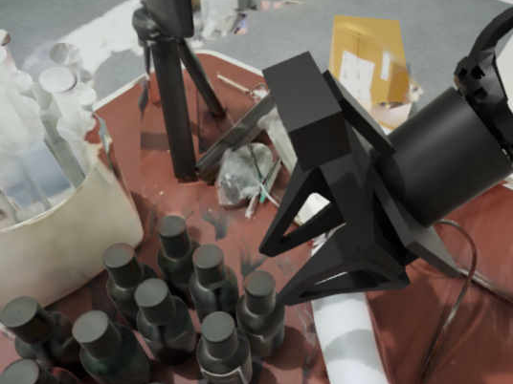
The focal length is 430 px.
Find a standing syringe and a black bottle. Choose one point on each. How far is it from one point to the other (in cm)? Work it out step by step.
Standing syringe: pixel (83, 129), depth ≈ 27.2 cm
Black bottle: pixel (166, 313), depth ≈ 27.9 cm
Offset across the image ≈ 12.9 cm
Depth offset = 27.9 - 27.2 = 0.7 cm
Total distance = √(offset across the image² + depth offset²) = √(12.9² + 0.7²) = 12.9 cm
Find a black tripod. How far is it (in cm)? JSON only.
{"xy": [159, 17], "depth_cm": 35.3}
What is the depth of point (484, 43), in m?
0.195
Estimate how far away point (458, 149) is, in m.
0.207
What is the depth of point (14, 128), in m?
0.253
